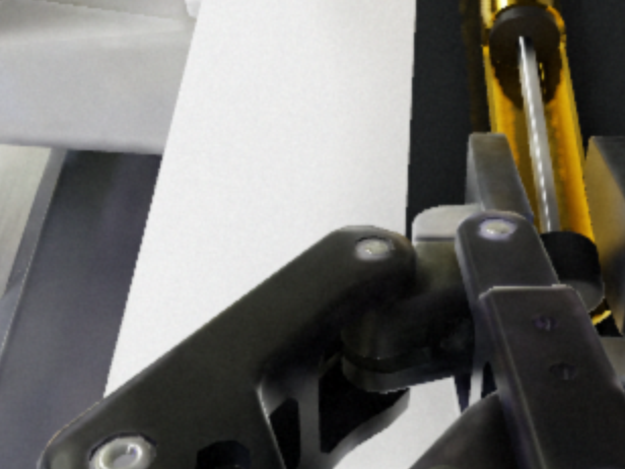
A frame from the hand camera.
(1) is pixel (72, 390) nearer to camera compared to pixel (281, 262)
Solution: No
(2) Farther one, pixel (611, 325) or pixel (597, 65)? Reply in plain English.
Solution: I think pixel (597, 65).
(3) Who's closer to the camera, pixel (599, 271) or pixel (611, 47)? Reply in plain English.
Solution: Pixel (599, 271) is closer.
